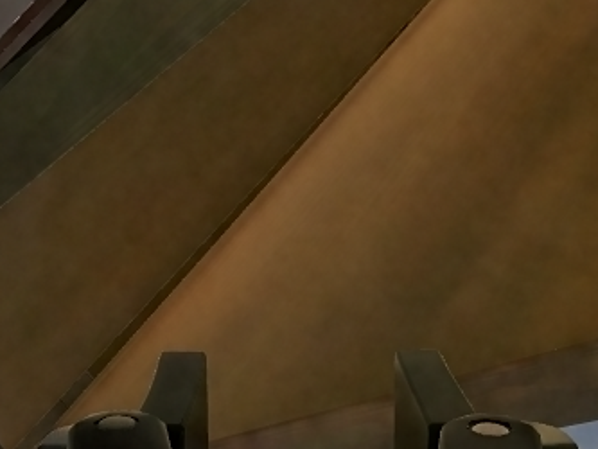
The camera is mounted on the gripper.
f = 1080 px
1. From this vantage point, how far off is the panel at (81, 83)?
8.5 inches
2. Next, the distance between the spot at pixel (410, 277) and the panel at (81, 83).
4.1 inches
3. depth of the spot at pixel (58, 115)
8.9 inches
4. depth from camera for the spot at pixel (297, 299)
13.0 inches
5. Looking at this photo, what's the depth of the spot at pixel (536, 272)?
9.0 inches
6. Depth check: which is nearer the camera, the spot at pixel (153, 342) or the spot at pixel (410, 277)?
The spot at pixel (410, 277)
